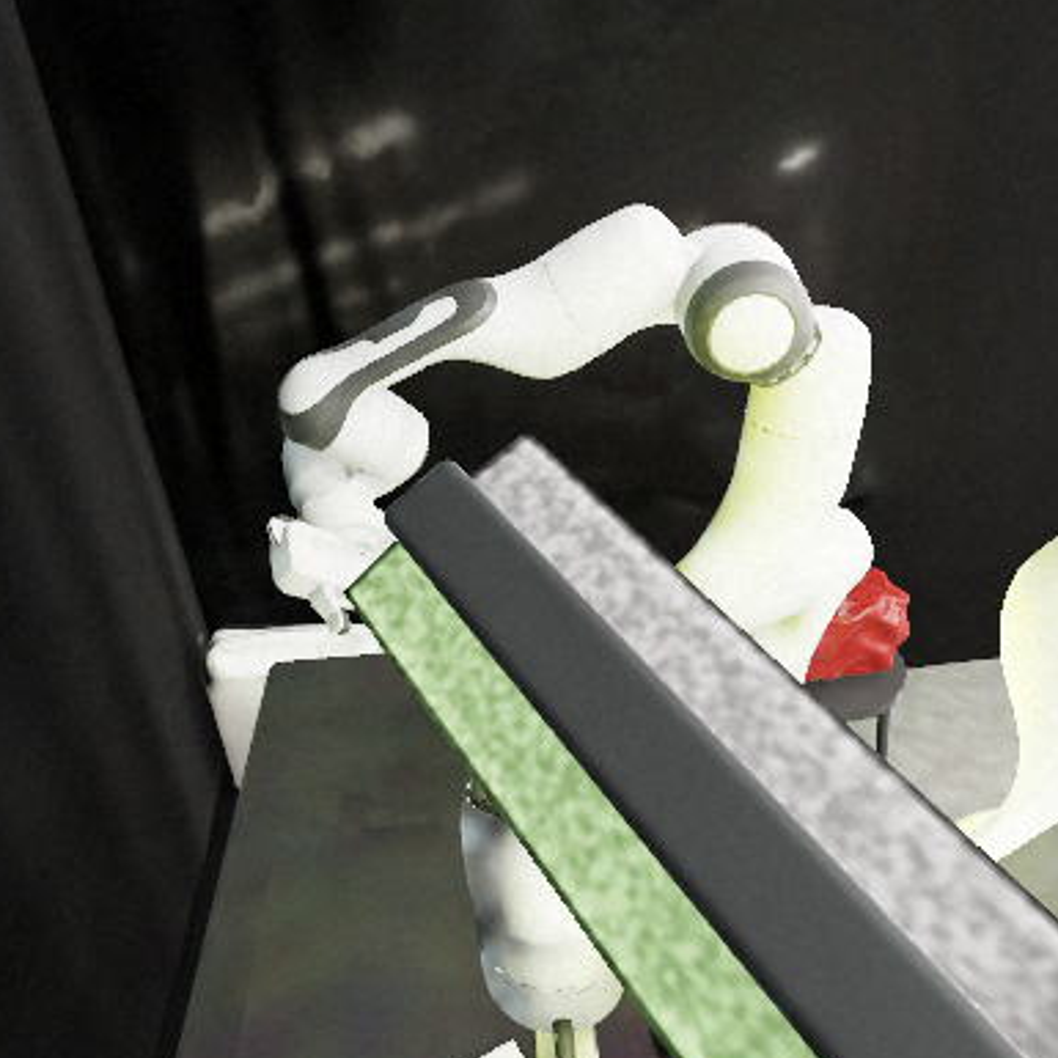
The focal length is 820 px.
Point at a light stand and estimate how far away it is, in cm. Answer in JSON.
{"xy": [768, 899], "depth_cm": 28.8}
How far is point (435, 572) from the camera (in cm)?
40.0
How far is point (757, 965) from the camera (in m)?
0.28
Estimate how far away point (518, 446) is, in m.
0.46
